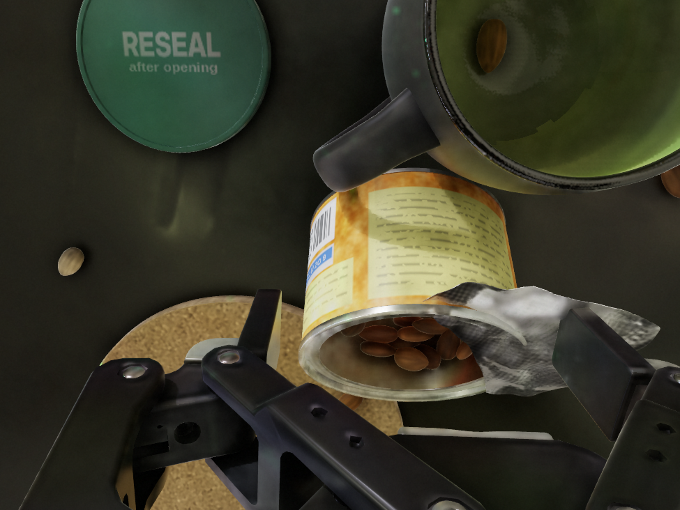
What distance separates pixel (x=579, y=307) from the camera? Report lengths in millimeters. About 153 mm.
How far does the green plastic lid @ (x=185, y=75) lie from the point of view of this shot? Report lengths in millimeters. About 229 mm.
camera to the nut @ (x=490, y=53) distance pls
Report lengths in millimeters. About 213 mm.
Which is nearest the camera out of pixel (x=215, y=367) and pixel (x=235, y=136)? Pixel (x=215, y=367).
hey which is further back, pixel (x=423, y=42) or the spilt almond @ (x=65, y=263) The spilt almond @ (x=65, y=263).
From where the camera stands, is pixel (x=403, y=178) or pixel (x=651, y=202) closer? Pixel (x=403, y=178).
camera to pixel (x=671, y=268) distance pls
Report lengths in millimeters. About 252 mm.
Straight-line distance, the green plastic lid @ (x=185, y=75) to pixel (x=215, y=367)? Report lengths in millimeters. About 168 mm.
